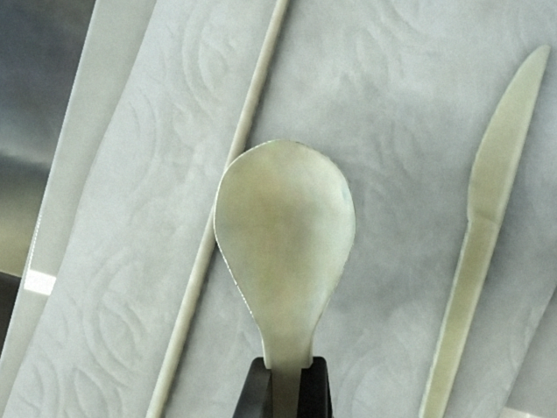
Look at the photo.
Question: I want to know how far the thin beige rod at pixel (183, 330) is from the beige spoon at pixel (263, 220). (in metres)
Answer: 0.066 m.

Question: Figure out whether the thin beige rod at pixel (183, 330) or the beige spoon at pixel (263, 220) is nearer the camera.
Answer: The beige spoon.

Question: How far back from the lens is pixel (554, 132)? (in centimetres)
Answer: 11.0 cm.

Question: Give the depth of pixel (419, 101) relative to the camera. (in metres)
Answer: 0.114 m.

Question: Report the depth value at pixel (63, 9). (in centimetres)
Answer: 29.7 cm.

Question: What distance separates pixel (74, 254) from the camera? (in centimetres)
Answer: 14.2 cm.

